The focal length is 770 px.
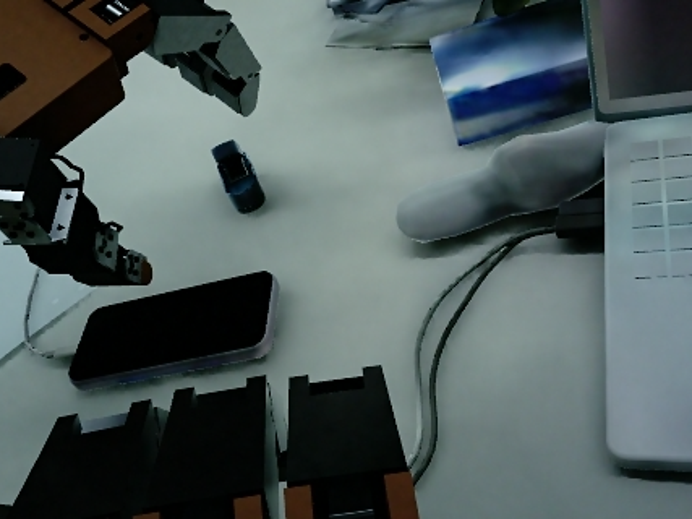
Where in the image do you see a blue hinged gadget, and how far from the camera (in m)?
(235, 185), 0.654 m

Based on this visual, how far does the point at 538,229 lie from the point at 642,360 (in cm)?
12.5

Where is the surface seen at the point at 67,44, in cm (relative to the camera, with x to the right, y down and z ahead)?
(-15.3, -11.8, 41.9)

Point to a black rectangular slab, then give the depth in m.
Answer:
[123,343], 0.545 m

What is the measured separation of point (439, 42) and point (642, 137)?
0.21 m

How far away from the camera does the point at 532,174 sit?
493 millimetres

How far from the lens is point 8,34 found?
0.42 meters

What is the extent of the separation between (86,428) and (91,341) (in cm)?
31.4

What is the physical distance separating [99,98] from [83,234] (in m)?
0.08

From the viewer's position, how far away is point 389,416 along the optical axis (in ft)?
0.73

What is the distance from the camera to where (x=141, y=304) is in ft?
1.87

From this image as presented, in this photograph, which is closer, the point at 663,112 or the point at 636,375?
the point at 636,375

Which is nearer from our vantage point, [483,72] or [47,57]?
[47,57]

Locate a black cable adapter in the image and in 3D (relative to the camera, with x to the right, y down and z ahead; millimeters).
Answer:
(576, 221), at (143, -24, 483)

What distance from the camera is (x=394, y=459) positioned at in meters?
0.20

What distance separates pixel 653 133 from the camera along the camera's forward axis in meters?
0.49

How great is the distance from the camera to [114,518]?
19.4cm

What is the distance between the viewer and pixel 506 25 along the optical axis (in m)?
0.63

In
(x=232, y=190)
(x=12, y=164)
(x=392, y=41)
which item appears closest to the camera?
(x=12, y=164)

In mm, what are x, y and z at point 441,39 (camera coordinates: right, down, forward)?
(80, -183, 646)
